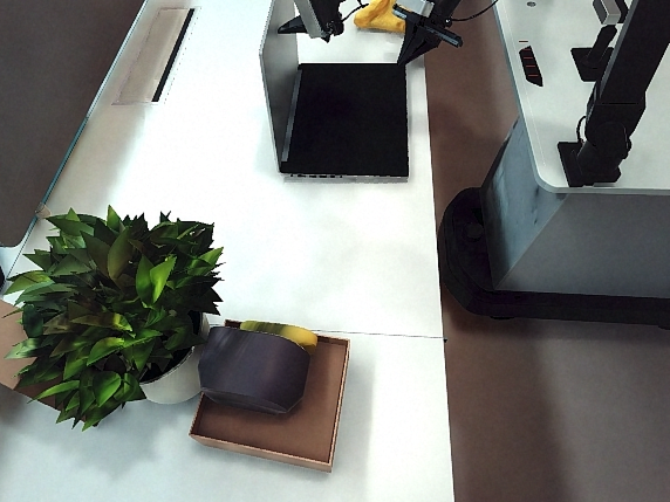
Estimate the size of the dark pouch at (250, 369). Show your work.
Physical size ~ 12.2 cm
Edges: (200, 360), (306, 381)
Apparent size = sqrt((306 - 200)**2 + (381 - 360)**2) = 108 px
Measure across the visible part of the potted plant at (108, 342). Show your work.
Physical size ~ 19.3 cm
Edges: (101, 419), (121, 218)
Apparent size = sqrt((121 - 101)**2 + (419 - 218)**2) = 202 px
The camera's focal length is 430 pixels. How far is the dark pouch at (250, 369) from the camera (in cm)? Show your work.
Depth = focal length * physical size / apparent size = 430 * 12.2 / 108 = 48.6 cm
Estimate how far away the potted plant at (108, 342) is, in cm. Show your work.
Depth = focal length * physical size / apparent size = 430 * 19.3 / 202 = 41.1 cm
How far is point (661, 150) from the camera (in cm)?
73.9
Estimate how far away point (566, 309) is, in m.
1.27
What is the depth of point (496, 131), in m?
1.83
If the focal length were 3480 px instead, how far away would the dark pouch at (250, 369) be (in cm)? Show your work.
Depth = focal length * physical size / apparent size = 3480 * 12.2 / 108 = 393.1 cm
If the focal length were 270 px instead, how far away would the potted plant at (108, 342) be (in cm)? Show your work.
Depth = focal length * physical size / apparent size = 270 * 19.3 / 202 = 25.8 cm
